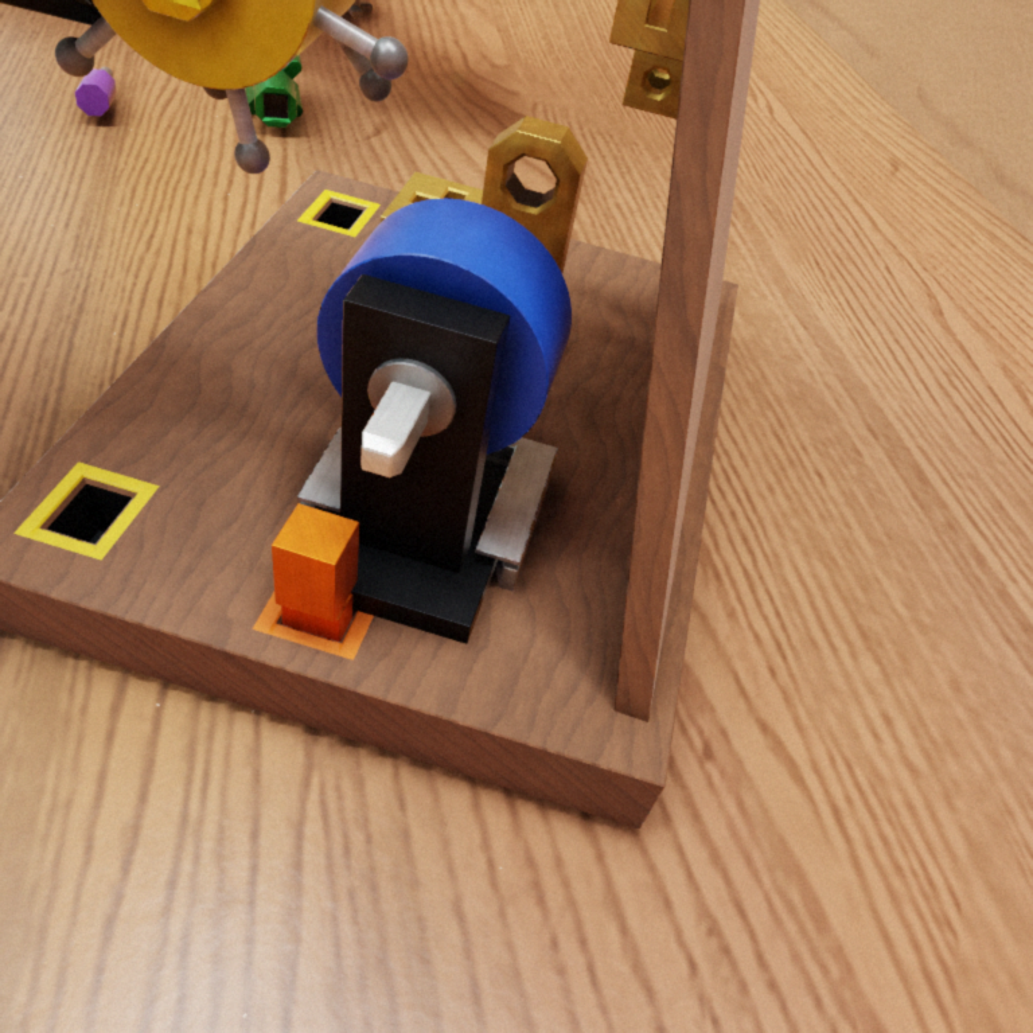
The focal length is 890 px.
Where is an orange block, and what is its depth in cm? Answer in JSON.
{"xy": [319, 566], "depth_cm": 18.2}
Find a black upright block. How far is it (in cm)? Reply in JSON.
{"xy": [431, 305], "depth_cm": 16.8}
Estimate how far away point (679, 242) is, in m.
0.148
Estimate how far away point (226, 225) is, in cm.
35.5
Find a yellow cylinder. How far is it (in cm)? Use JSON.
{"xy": [260, 31], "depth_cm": 16.0}
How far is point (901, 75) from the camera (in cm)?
55.0
